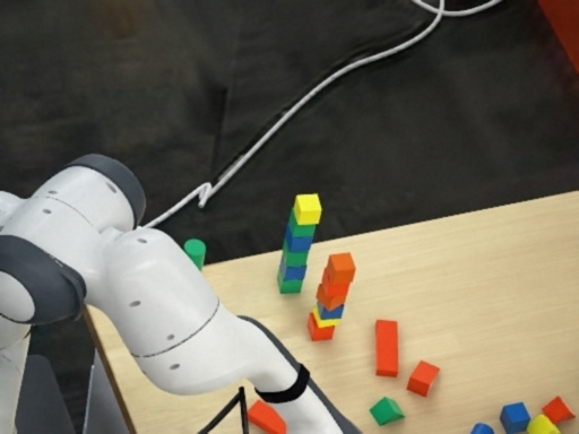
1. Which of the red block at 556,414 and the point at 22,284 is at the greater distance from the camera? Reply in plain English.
the red block at 556,414
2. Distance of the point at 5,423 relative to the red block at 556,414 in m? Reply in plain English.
The distance is about 0.85 meters.
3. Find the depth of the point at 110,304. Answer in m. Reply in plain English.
Its depth is about 2.39 meters.
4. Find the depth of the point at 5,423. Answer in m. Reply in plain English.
That's 2.63 meters.
